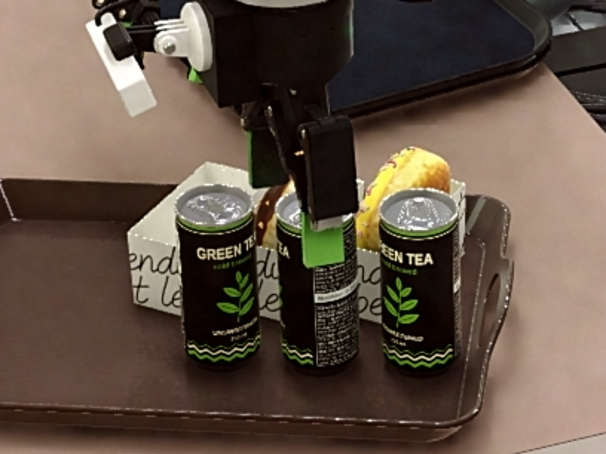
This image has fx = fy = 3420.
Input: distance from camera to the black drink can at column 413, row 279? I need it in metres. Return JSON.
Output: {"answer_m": 2.22}
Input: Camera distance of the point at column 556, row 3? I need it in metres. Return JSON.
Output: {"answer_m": 2.98}
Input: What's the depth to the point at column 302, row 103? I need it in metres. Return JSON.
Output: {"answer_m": 1.96}
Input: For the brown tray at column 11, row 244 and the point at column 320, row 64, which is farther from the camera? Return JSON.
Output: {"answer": "brown tray at column 11, row 244"}
